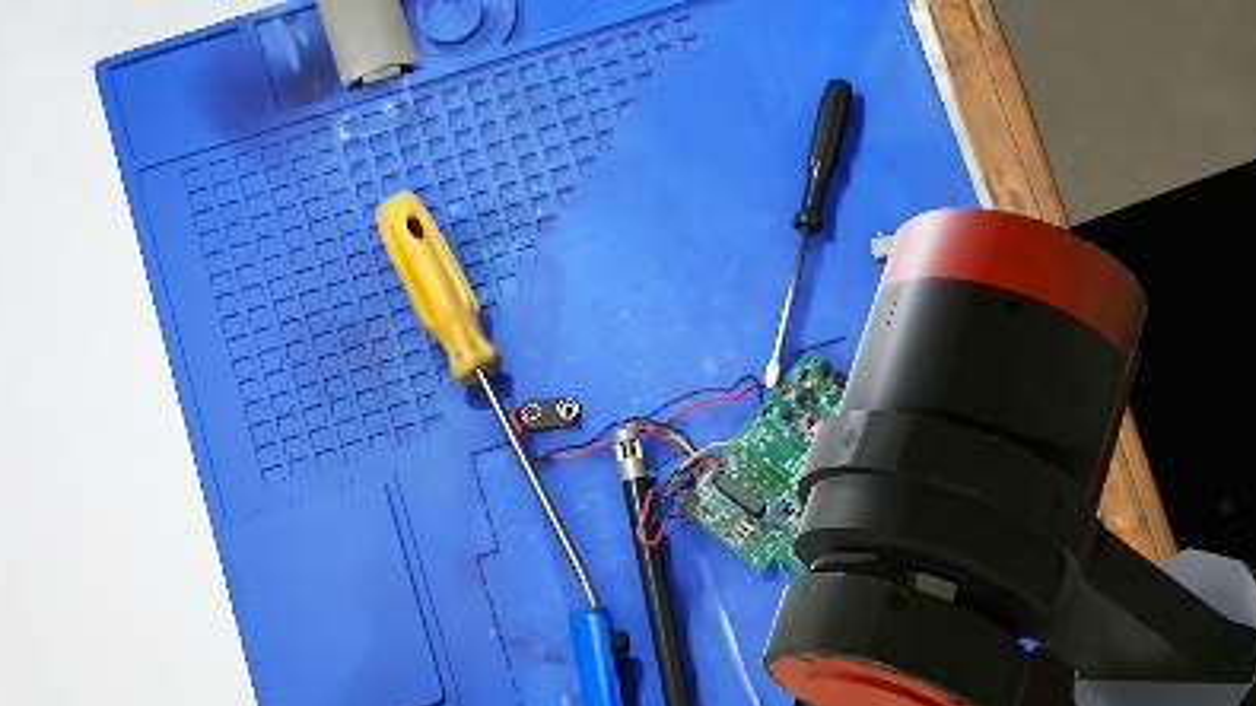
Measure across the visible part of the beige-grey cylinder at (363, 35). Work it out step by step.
Physical size ≈ 2.9 cm
Edges: (330, 46), (406, 22)
Apparent size = √((406 − 330)² + (46 − 22)²) = 80 px
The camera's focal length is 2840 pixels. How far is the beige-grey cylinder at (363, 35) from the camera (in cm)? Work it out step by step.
Distance = focal length × physical size / apparent size = 2840 × 2.9 / 80 = 103.0 cm
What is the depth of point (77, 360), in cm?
103.1
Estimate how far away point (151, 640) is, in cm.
99.6
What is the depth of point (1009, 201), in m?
1.017
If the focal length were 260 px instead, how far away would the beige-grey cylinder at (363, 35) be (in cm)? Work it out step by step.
Distance = focal length × physical size / apparent size = 260 × 2.9 / 80 = 9.4 cm
